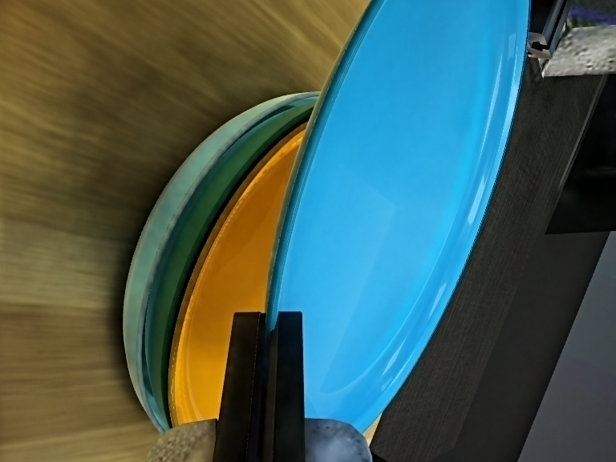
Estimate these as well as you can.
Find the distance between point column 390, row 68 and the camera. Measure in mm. 138 millimeters
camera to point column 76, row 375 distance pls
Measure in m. 0.211 meters
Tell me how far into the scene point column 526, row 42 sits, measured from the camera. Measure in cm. 21.5 centimeters
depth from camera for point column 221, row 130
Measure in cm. 21.3 centimeters
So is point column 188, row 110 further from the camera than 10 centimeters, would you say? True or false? True
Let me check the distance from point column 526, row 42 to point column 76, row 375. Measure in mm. 220 millimeters
